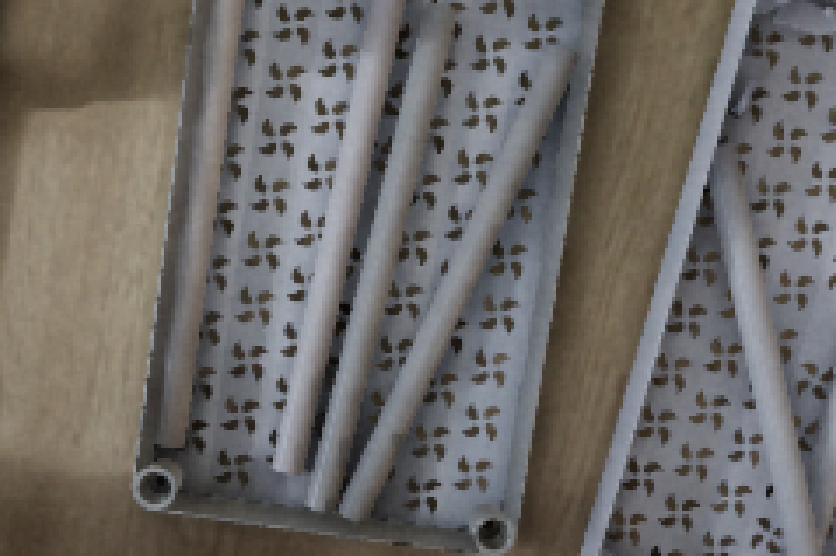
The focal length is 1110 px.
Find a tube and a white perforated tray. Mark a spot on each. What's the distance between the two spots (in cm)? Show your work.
Tube: at (334, 435), depth: about 57.3 cm
White perforated tray: at (550, 208), depth: about 57.7 cm
Gap in the image plane: about 16.4 cm
Depth gap = 57.7 - 57.3 = 0.4 cm
Total distance = sqrt(gap in the image plane^2 + depth gap^2) = sqrt(16.4^2 + 0.4^2) = 16.4 cm
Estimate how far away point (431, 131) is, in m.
0.57
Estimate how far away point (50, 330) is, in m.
0.58
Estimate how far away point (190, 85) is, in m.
0.55
